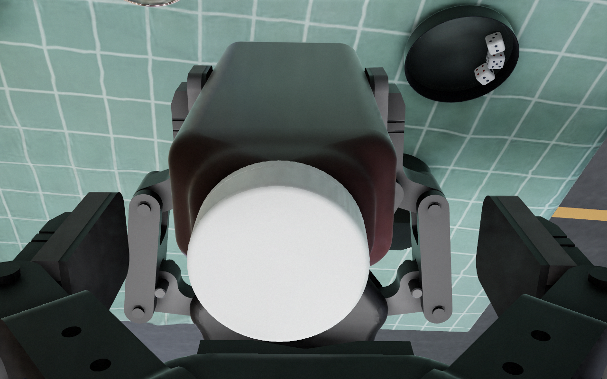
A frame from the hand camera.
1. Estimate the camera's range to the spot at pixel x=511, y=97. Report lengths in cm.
50.9
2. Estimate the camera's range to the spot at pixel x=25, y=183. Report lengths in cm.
60.1
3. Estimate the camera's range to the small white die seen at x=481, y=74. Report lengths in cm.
47.2
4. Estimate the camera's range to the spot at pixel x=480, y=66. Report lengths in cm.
47.7
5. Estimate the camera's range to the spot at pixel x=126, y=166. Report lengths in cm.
58.1
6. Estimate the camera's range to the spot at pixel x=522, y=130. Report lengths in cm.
54.2
